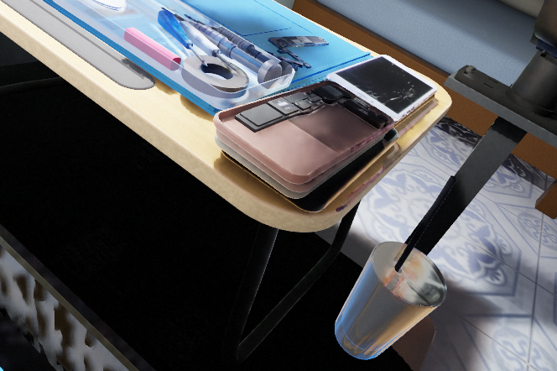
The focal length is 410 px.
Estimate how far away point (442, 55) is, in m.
1.36
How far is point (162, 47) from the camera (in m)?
0.28
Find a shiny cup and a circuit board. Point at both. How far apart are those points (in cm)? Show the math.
Shiny cup: pixel (391, 296), depth ~ 41.7 cm
Circuit board: pixel (279, 40), depth ~ 42.7 cm
Gap in the image plane ~ 28.8 cm
Depth gap = 42.7 - 41.7 = 1.0 cm
Distance = sqrt(gap in the image plane**2 + depth gap**2) = sqrt(28.8**2 + 1.0**2) = 28.8 cm
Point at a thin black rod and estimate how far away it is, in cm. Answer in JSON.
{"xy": [419, 234], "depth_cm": 41.9}
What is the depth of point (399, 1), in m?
1.38
